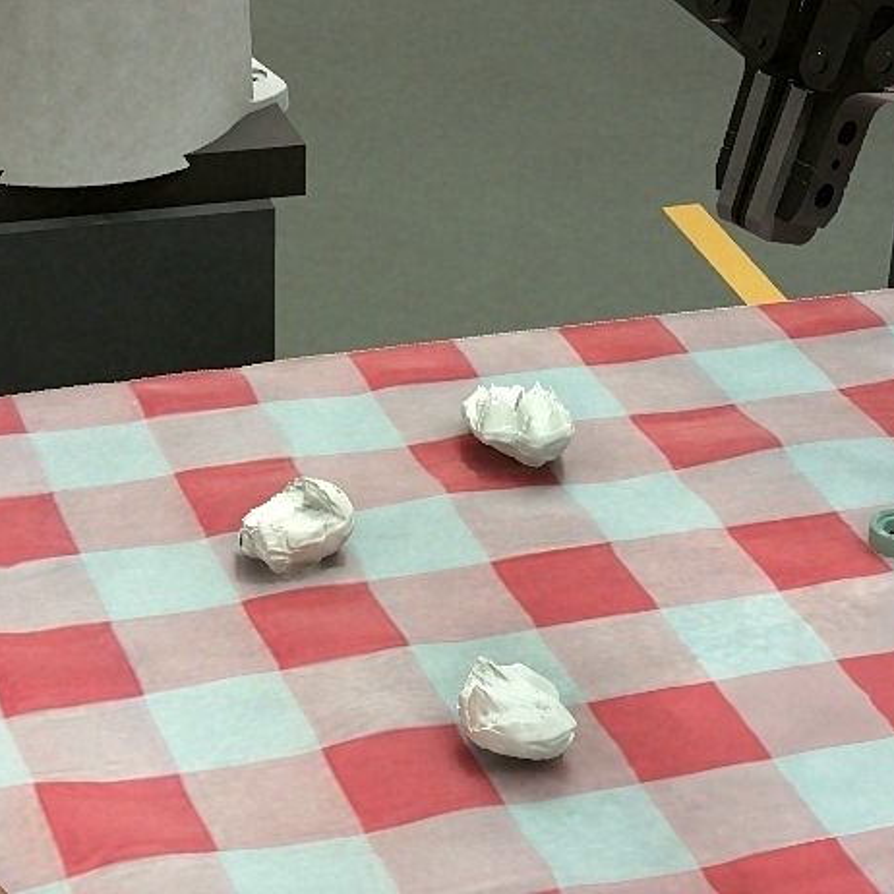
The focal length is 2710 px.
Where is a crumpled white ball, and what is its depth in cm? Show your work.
Location: (527, 705)
Endpoints: (458, 698), (576, 722)
Size in the image = √((576 - 458)² + (722 - 698)²) = 120 px
Physical size ≈ 3.4 cm
Depth = focal length · physical size / size in the image = 2710 · 3.4 / 120 = 76.8 cm
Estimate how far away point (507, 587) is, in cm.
84.5
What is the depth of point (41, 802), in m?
0.725
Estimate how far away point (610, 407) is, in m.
0.951
